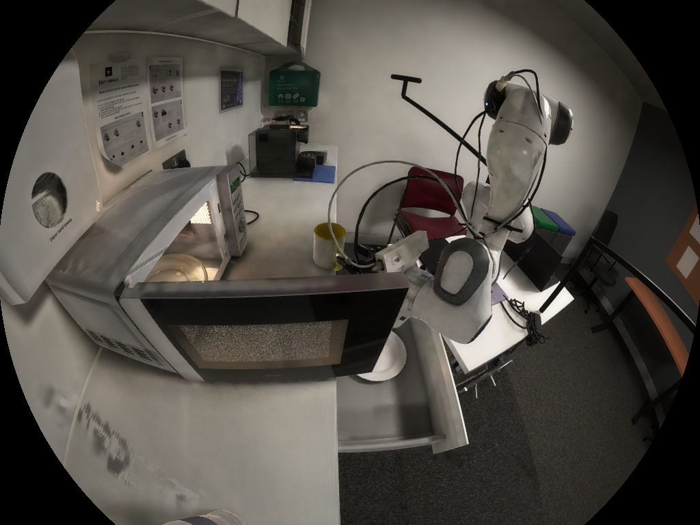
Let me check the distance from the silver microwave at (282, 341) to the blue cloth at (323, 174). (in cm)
102 cm.
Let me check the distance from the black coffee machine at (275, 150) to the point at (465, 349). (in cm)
110 cm.
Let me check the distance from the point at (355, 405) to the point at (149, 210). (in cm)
65 cm.
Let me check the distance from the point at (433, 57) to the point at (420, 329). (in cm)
178 cm.
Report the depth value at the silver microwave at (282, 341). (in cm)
30 cm.
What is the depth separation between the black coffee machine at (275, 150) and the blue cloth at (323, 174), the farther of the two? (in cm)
17 cm.
